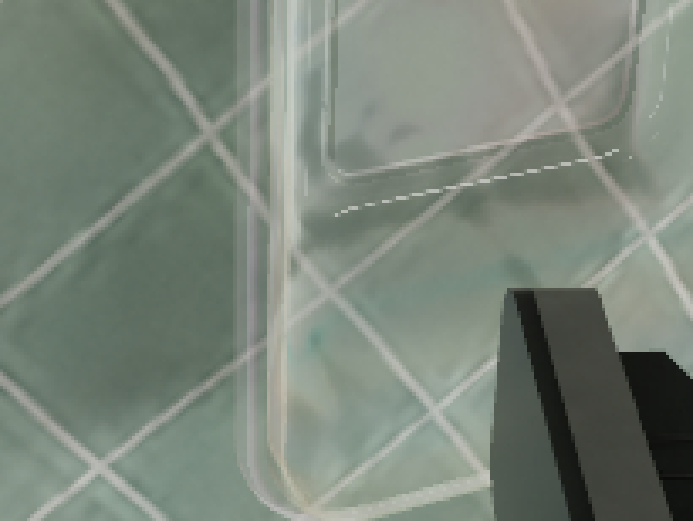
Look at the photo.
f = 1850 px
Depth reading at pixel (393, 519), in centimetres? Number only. 33.2
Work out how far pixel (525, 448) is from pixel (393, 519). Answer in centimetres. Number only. 19.6
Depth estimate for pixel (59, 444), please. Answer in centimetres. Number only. 29.0
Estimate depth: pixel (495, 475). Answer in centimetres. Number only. 15.5
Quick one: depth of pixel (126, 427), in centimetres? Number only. 29.5
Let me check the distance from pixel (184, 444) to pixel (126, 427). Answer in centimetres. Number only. 1.2
